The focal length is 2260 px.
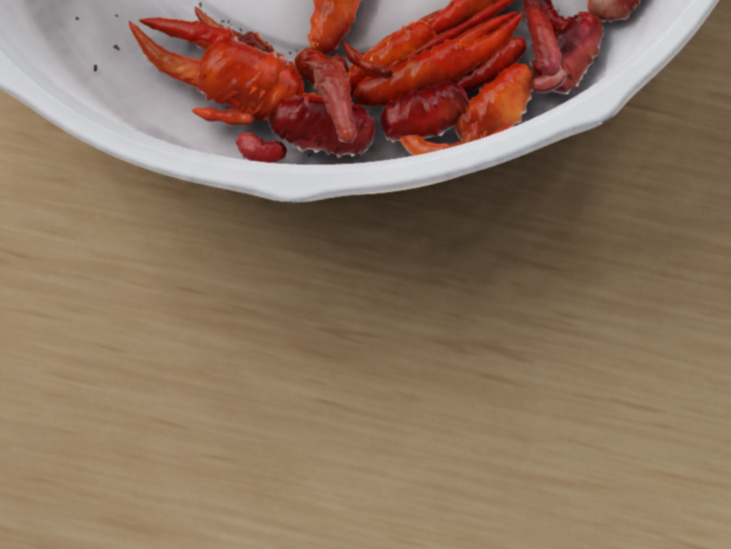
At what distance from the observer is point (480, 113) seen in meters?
0.623

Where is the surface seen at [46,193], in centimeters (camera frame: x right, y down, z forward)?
(-8.9, -2.3, 63.5)

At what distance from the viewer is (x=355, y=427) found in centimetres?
62.6

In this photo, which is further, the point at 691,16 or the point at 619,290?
the point at 619,290

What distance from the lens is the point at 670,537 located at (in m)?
0.623

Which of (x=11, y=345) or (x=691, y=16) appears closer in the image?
(x=691, y=16)

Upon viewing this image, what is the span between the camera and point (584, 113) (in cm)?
54.5

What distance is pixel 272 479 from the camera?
0.624m

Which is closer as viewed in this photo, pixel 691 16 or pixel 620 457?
pixel 691 16

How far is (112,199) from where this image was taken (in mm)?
635

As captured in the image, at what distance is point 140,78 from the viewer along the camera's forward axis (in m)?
0.640

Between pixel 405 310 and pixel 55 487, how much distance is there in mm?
108

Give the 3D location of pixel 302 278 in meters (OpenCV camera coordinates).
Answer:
(-0.018, 0.001, 0.633)

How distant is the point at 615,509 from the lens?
624 mm

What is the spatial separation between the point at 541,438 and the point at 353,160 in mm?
94

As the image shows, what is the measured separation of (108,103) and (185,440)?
3.79 inches

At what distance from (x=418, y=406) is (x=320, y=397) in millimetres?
27

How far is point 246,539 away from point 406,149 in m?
0.117

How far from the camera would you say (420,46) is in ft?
2.071

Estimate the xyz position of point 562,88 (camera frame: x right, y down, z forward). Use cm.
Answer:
(5.5, -5.2, 62.8)

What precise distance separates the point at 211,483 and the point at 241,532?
0.052 ft
